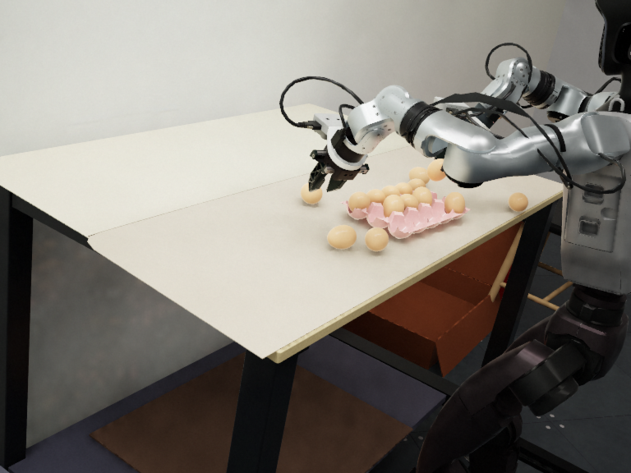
<question>depth from camera for the point at (608, 387)</question>
<answer>2.58 m</answer>
<question>What's the camera depth reading for the point at (54, 461)?</question>
<answer>1.55 m</answer>
<question>What depth does the camera see the loose brown egg at (344, 232) at?</question>
<answer>1.20 m</answer>
<question>Estimate how far the point at (593, 338) lies from the pink egg carton at (421, 222) in the physical scene.</question>
<answer>0.36 m</answer>
<question>For this image, determine the depth of the pink egg carton at (421, 222).</question>
<answer>1.39 m</answer>
